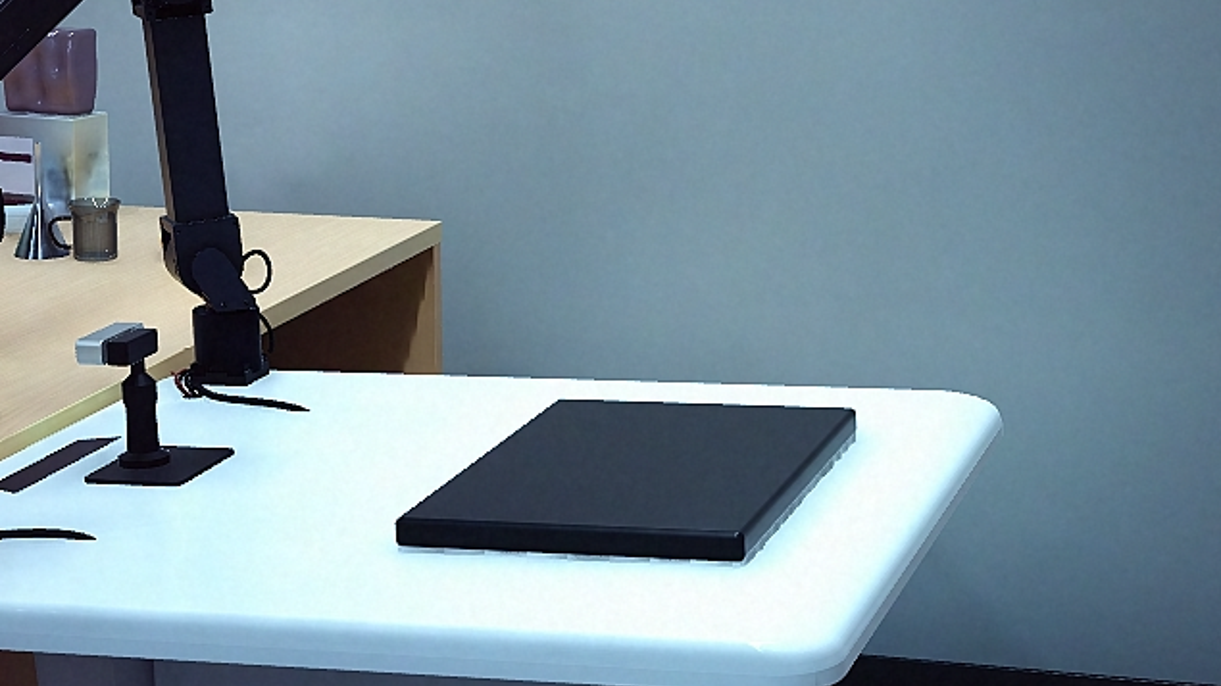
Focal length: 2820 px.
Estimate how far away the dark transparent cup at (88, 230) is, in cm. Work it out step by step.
True span ≈ 7.6 cm
Endpoints: (48, 230), (117, 230)
Apparent span = 117 - 48 = 69 px
Depth = focal length × true span / apparent span = 2820 × 7.6 / 69 = 310.6 cm
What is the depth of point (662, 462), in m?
2.161
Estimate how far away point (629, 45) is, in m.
3.885
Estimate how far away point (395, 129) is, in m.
3.996
